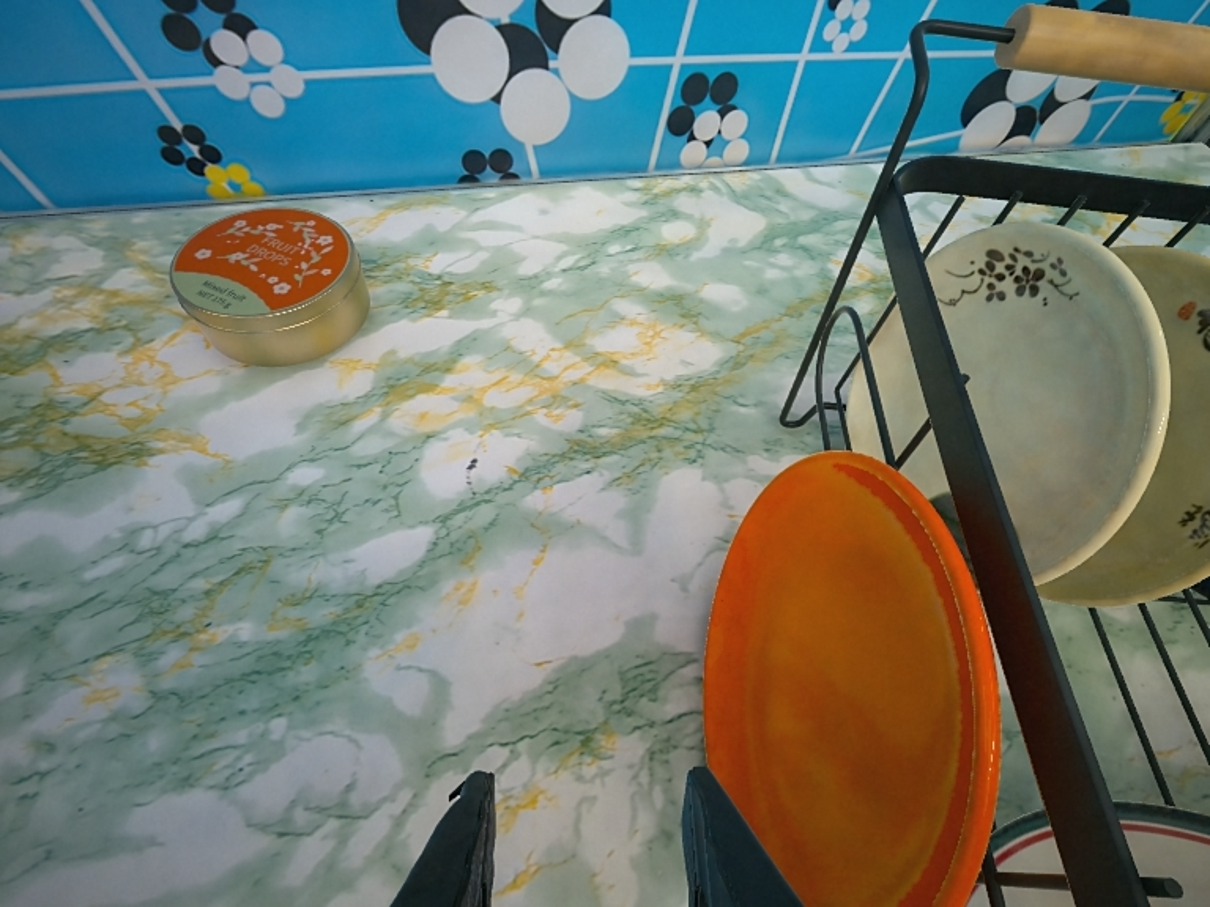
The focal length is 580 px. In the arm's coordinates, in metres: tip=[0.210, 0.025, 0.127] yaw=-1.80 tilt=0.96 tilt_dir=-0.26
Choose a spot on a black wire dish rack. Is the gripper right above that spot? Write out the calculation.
Black wire dish rack: pixel (1081, 811)
Spot straight below the gripper: (565, 824)
Offset right in the image ≈ 0.091 m
Offset up in the image ≈ -0.001 m
Image right, in the arm's axes = (cos(yaw), sin(yaw)) = (cos(-1.80), sin(-1.80)) = (-0.227, -0.974)
Image up, in the arm's axes = (-sin(yaw), cos(yaw)) = (0.974, -0.227)
Move = offset right * image right + offset up * image up = 0.091 * (-0.227, -0.974) + (-0.001) * (0.974, -0.227) = (-0.022, -0.088) m
Goal = tip + move = (0.210, 0.025) + (-0.022, -0.088) = (0.188, -0.063) m
Length of the move = sqrt((-0.022)^2 + (-0.088)^2) = 0.091 m
Lined up (within 0.02 m)? 0.091 >= 0.02, so no
